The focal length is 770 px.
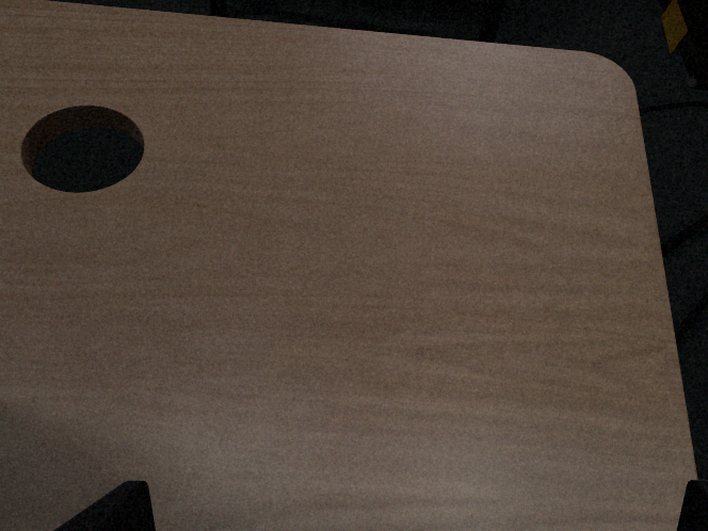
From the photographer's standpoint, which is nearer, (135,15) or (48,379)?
(48,379)

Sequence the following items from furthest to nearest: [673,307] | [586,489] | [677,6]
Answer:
[677,6], [673,307], [586,489]

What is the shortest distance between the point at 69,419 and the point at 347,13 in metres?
1.080

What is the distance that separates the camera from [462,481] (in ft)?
0.911

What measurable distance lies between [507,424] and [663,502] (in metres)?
0.063

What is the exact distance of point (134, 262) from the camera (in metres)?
0.311

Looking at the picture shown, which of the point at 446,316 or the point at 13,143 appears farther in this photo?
the point at 13,143

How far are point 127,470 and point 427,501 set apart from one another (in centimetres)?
10.5

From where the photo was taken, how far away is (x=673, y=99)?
3.969 feet

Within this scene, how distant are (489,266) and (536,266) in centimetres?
2.0

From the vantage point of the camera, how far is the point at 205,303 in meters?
0.305

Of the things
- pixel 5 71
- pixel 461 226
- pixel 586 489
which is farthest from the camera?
pixel 5 71

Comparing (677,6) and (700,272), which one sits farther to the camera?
(677,6)

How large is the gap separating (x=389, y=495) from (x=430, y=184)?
0.134 meters

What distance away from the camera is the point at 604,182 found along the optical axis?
34.2 cm

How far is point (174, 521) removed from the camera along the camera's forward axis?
26.7 cm

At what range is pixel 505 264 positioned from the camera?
0.320 meters

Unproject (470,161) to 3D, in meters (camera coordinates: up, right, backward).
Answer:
(0.047, 0.052, -0.344)

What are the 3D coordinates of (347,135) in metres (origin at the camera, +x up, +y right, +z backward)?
(0.058, -0.003, -0.346)

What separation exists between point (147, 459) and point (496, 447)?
125 mm

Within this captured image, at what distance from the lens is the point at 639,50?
1255 millimetres

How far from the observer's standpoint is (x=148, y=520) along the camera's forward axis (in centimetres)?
11.3

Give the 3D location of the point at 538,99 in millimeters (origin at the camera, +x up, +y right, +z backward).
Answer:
(79, 88, -363)
